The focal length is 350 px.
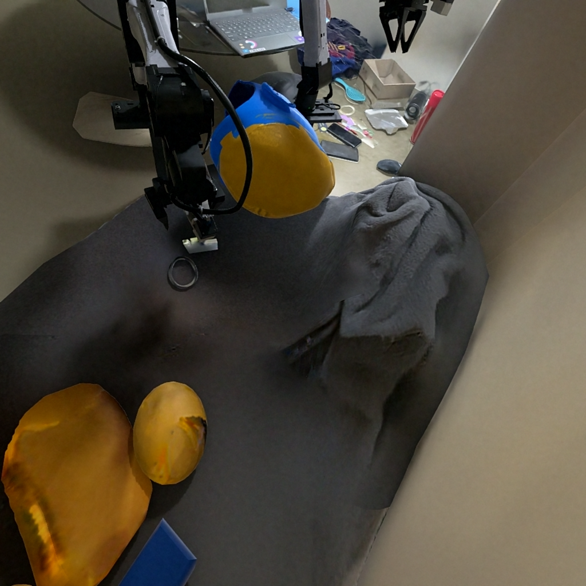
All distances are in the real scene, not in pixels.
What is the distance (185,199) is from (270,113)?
368 mm

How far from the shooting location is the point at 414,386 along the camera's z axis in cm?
61.8

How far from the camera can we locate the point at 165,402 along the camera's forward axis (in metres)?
0.615

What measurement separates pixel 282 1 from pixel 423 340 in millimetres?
1342

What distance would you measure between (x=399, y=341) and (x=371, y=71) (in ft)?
5.175

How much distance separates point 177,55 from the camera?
0.489 m

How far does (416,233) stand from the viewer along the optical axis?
71.7 centimetres

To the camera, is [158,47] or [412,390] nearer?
[158,47]

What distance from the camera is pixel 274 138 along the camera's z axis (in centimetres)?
74.9

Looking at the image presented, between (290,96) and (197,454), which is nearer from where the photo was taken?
(197,454)

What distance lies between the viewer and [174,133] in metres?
0.515

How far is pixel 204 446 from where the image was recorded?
0.624 metres

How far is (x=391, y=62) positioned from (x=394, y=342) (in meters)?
1.737

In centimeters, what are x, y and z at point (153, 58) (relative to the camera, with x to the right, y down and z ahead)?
(-19.9, -33.3, 49.1)

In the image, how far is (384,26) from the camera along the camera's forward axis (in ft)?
2.507

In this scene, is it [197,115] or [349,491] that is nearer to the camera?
[197,115]

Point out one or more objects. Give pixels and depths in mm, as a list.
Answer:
- grey blanket (409, 229): 722 mm
- black phone (337, 133): 1555 mm
- dark grey phone (353, 155): 1507 mm

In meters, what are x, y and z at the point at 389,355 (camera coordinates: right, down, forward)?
(0.175, 0.113, 0.627)
